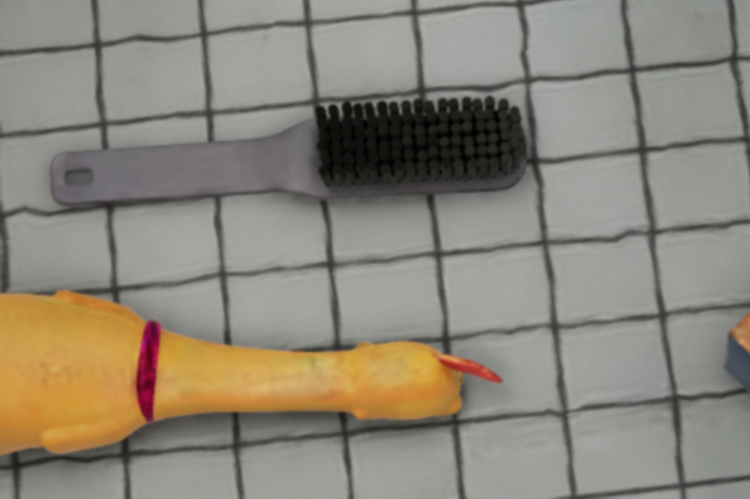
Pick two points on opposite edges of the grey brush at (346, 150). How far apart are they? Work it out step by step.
True size ≈ 21.2 cm
Edge pixels: (51, 165), (526, 142)
Size in the image = √((526 − 51)² + (165 − 142)²) = 476 px
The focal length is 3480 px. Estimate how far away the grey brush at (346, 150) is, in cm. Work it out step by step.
Distance = focal length × true size ÷ size in the image = 3480 × 21.2 ÷ 476 = 155.0 cm
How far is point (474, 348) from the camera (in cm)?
152.3
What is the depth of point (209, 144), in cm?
154.6
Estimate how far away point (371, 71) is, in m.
1.562
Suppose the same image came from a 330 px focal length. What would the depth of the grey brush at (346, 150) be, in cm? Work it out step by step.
Distance = focal length × true size ÷ size in the image = 330 × 21.2 ÷ 476 = 14.7 cm
